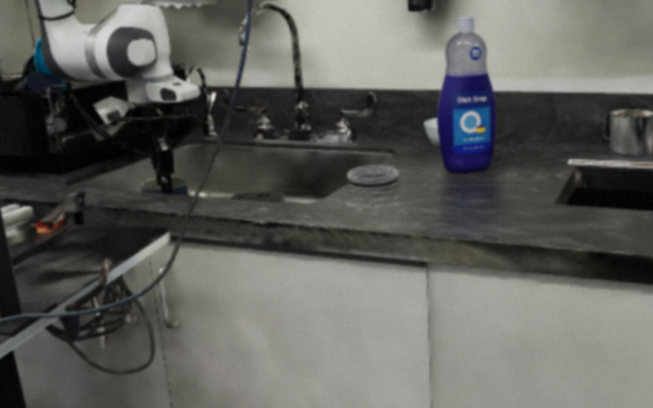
What depth does the camera see the metal mug at (630, 121) at? (Unit: centimeters) approximately 128 cm
Where along the depth axis is the blue dish soap bottle at (464, 111), counting from the camera? (Unit: centimeters) approximately 123 cm
From where this photo was taken, how far away is the spot at pixel (447, 211)? (Unit: centimeters) approximately 107 cm
Can you measure the spot at pixel (447, 211) to the metal mug at (630, 121)? (Unit: centimeters) approximately 46 cm
How far from the camera would you say the spot at pixel (367, 235) is? (Unit: centimeters) approximately 102 cm
